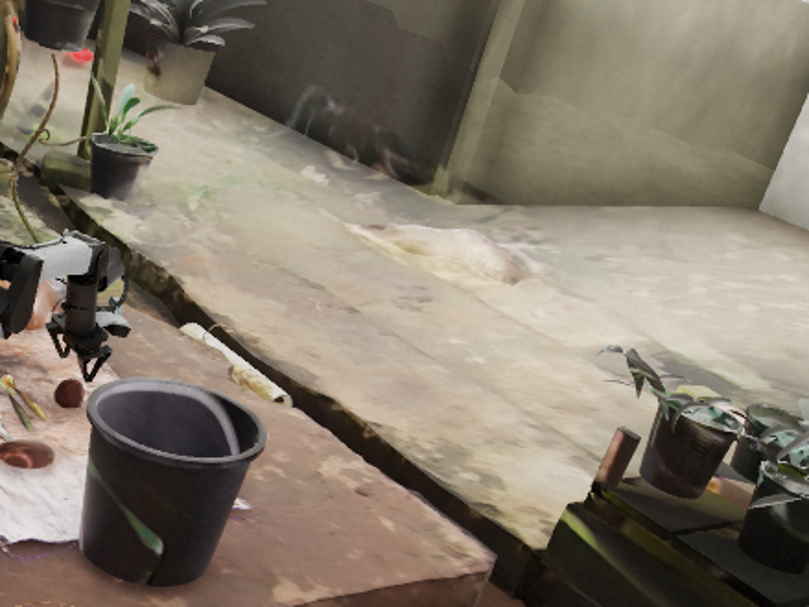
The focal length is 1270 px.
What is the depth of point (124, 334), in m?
2.379
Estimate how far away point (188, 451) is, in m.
2.062
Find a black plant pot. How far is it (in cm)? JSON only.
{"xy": [174, 493], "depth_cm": 183.4}
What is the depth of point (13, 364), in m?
2.516
